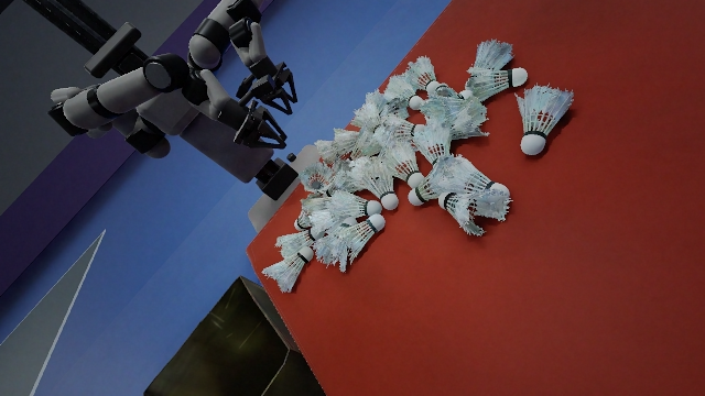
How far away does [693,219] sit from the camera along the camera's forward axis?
0.842 feet

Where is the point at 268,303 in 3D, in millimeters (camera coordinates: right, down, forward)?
(-197, 246, 709)

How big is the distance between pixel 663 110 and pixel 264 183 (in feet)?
3.919

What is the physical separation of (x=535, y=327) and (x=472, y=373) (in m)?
0.074

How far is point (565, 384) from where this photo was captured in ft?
0.810

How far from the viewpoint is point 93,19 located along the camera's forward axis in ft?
2.855

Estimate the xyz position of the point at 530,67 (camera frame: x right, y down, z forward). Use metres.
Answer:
(0.282, -0.207, 0.481)

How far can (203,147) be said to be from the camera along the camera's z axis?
1012 millimetres

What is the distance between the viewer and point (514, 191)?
37.4 centimetres

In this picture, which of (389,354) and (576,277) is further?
(389,354)

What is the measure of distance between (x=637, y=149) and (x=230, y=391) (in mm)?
1001

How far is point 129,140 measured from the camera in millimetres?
922

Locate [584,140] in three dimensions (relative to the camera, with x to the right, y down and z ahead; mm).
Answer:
(273, -68, 357)

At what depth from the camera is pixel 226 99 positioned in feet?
1.983

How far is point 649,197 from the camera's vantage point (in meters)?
0.285

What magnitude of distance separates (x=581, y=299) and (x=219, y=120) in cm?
63.9

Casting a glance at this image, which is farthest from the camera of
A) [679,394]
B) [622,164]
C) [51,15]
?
[51,15]

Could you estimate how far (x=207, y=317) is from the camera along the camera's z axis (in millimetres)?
758

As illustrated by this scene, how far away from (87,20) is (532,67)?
1.164 m

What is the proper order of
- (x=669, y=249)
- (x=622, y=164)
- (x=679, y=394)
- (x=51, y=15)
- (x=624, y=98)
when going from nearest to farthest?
1. (x=679, y=394)
2. (x=669, y=249)
3. (x=622, y=164)
4. (x=624, y=98)
5. (x=51, y=15)

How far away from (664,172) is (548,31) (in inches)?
13.14

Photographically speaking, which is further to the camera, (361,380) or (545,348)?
(361,380)

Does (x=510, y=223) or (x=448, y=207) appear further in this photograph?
(x=448, y=207)
